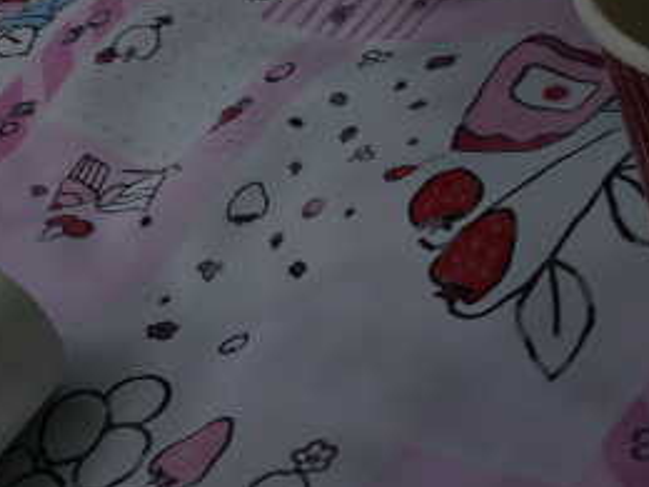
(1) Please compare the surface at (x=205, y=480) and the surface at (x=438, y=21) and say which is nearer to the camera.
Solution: I'd say the surface at (x=205, y=480).
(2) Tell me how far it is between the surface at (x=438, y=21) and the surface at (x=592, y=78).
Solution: Somewhere around 8.3 cm.
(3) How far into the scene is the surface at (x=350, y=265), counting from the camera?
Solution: About 34.9 cm from the camera.
